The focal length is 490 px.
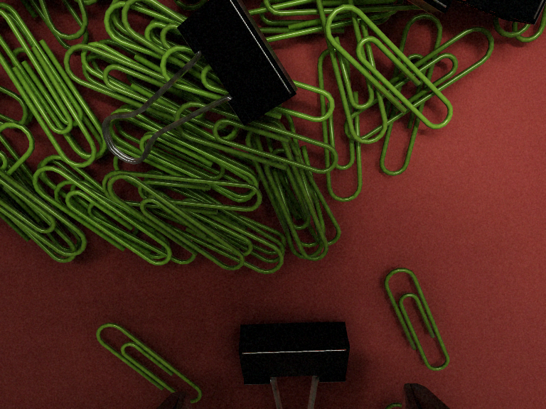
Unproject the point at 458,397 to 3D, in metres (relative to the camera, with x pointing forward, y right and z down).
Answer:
(0.127, 0.048, 0.050)

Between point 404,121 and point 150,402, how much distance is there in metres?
0.09

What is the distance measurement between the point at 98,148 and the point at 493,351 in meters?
0.10

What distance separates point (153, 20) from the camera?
0.09m

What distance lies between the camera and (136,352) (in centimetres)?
12.1

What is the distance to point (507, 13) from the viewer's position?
80 mm

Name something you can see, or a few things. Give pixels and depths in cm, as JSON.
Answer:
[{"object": "black binder clip", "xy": [313, 339], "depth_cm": 11.1}, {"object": "green paper clip", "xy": [298, 33], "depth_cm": 8.8}]

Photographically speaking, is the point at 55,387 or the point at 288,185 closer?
the point at 288,185

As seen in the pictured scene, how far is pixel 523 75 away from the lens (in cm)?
9.5

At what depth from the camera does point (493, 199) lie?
105 mm

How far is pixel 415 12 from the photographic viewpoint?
0.09 meters

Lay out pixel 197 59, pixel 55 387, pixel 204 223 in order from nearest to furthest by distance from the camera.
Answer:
pixel 197 59
pixel 204 223
pixel 55 387

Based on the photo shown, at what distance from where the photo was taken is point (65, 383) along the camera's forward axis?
0.409ft

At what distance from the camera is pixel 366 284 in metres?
0.11

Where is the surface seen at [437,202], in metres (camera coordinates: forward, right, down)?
(0.106, 0.035, 0.000)

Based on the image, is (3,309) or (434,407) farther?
(3,309)

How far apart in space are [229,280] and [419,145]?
0.168ft

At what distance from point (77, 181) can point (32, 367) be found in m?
0.06
